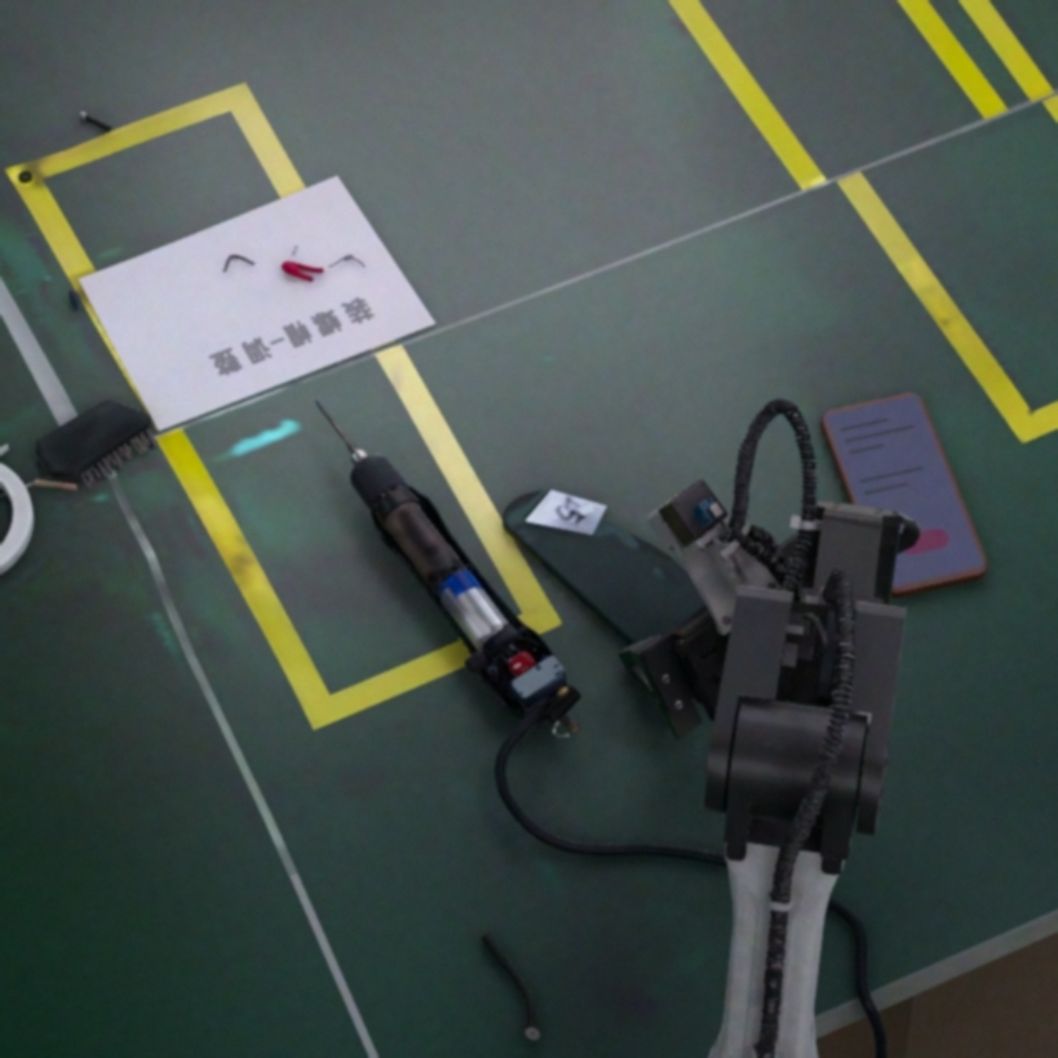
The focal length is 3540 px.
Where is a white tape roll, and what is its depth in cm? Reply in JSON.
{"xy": [17, 499], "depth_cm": 240.4}
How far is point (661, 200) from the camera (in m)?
2.555
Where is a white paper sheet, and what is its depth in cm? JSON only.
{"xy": [267, 320], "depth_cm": 249.8}
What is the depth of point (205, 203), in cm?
256.5
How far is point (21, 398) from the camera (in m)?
2.467
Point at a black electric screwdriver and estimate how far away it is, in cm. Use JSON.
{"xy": [481, 613], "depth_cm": 230.1}
